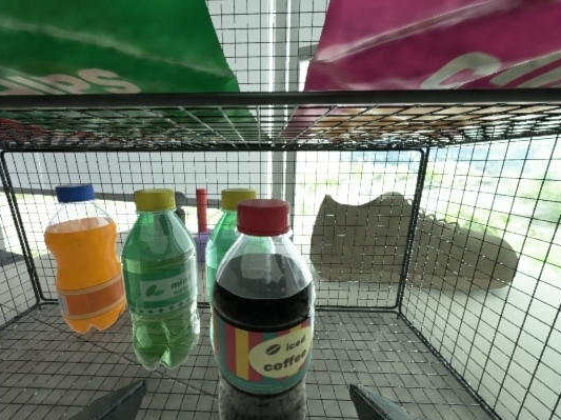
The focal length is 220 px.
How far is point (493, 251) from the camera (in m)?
0.340
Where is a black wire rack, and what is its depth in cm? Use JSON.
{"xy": [271, 98], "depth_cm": 6.2}
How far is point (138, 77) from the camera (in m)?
0.072
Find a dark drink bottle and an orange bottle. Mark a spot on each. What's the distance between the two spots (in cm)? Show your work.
Dark drink bottle: pixel (277, 331), depth ≈ 10.9 cm
Orange bottle: pixel (102, 295), depth ≈ 23.8 cm
Difference across the image ≈ 18.1 cm
Depth difference = 23.8 - 10.9 = 12.9 cm
Straight-line distance = √(difference across the image² + depth difference²) = √(18.1² + 12.9²) = 22.2 cm
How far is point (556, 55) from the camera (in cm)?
5.8
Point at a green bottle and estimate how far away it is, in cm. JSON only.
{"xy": [154, 271], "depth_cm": 17.2}
